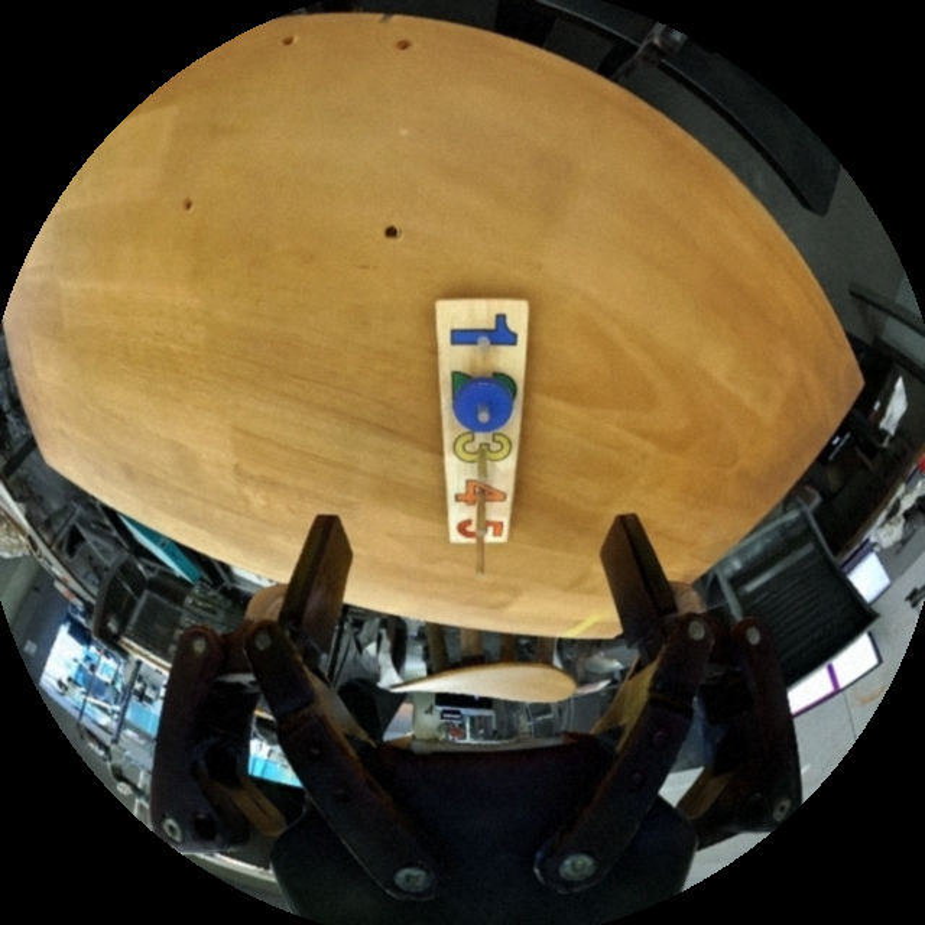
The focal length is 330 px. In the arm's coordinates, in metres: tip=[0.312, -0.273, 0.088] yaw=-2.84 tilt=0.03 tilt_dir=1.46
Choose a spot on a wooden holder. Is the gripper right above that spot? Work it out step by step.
Wooden holder: pixel (474, 344)
Where the gripper would land: (472, 371)
Error right in the image ≈ 0.002 m
Error up in the image ≈ 0.018 m
Image right, in the arm's axes = (cos(yaw), sin(yaw)) = (cos(-2.84), sin(-2.84)) = (-0.955, -0.297)
Image up, in the arm's axes = (-sin(yaw), cos(yaw)) = (0.297, -0.955)
Move = error right * image right + error up * image up = 0.002 * (-0.955, -0.297) + 0.018 * (0.297, -0.955) = (0.003, -0.018) m
Goal = tip + move = (0.312, -0.273) + (0.003, -0.018) = (0.315, -0.291) m
Distance to move = sqrt(0.003^2 + (-0.018)^2) = 0.018 m
Lined up (within 0.02 m)? 0.018 < 0.02, so yes
